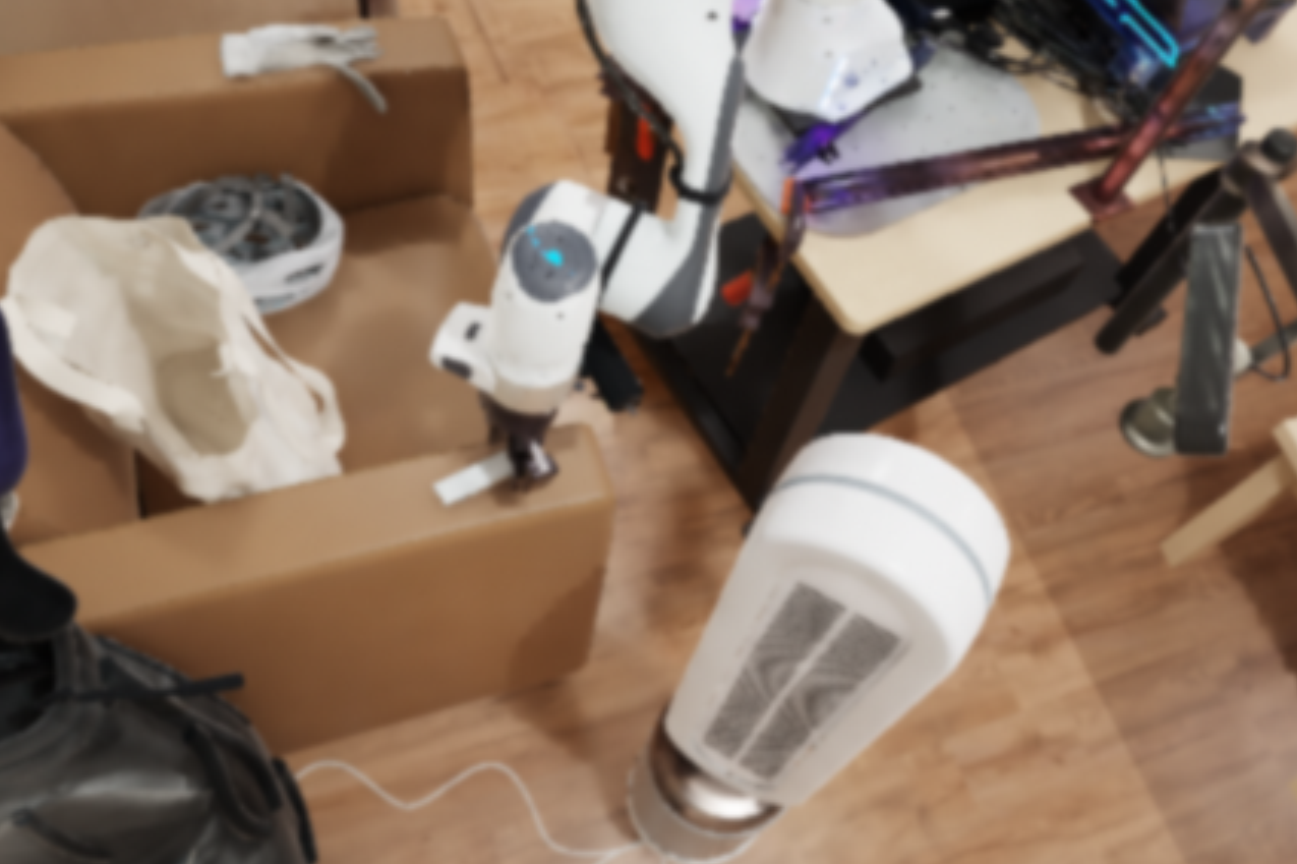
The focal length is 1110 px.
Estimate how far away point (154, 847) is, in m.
1.184
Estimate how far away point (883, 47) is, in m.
1.348
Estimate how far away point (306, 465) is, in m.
1.280
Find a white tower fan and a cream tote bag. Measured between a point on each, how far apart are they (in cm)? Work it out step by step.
White tower fan: at (859, 575), depth: about 85.5 cm
Cream tote bag: at (190, 370), depth: about 143.1 cm
Gap across the image: about 81.2 cm
Depth gap = 143.1 - 85.5 = 57.6 cm
Distance = sqrt(gap across the image^2 + depth gap^2) = sqrt(81.2^2 + 57.6^2) = 99.6 cm
